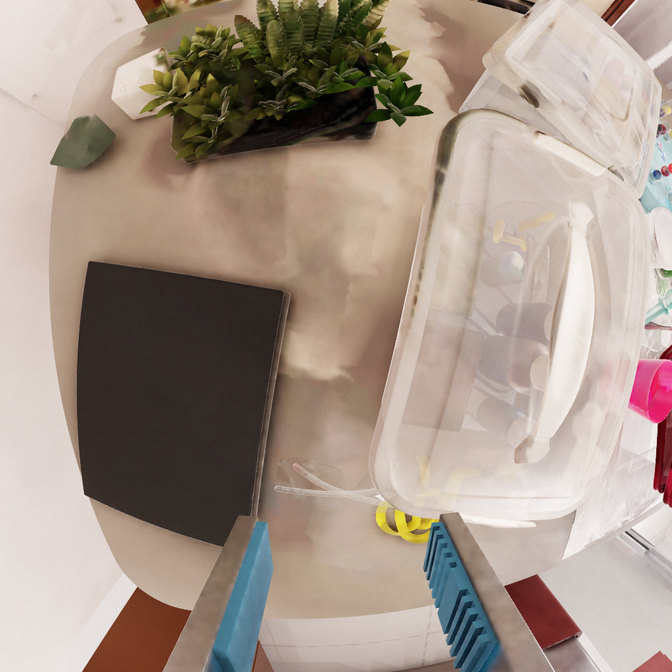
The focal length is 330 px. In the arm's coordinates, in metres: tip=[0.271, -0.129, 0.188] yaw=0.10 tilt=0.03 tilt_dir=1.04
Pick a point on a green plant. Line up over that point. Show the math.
Green plant: pixel (324, 49)
Spot straight below the gripper: (336, 392)
Offset right in the picture ≈ -0.012 m
Offset up in the picture ≈ 0.293 m
Picture right, in the arm's axes = (cos(yaw), sin(yaw)) = (cos(0.10), sin(0.10)) = (0.995, 0.100)
Picture up, in the arm's axes = (-sin(yaw), cos(yaw)) = (-0.100, 0.995)
Move = offset right · picture right + offset up · picture up = -0.012 · (0.995, 0.100) + 0.293 · (-0.100, 0.995) = (-0.041, 0.290) m
Target = tip + move = (0.271, -0.129) + (-0.041, 0.290) = (0.230, 0.161) m
Length of the move = √((-0.041)² + 0.290²) = 0.293 m
Lined up already (within 0.02 m)? 0.293 ≥ 0.02, so no
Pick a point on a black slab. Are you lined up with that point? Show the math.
Black slab: pixel (146, 415)
Spot straight below the gripper: (336, 392)
Offset right in the picture ≈ -0.179 m
Offset up in the picture ≈ -0.023 m
Picture right, in the arm's axes = (cos(yaw), sin(yaw)) = (cos(0.10), sin(0.10)) = (0.995, 0.100)
Picture up, in the arm's axes = (-sin(yaw), cos(yaw)) = (-0.100, 0.995)
Move = offset right · picture right + offset up · picture up = -0.179 · (0.995, 0.100) + (-0.023) · (-0.100, 0.995) = (-0.176, -0.041) m
Target = tip + move = (0.271, -0.129) + (-0.176, -0.041) = (0.095, -0.170) m
Length of the move = √((-0.176)² + (-0.041)²) = 0.181 m
Lined up (within 0.02 m)? 0.181 ≥ 0.02, so no
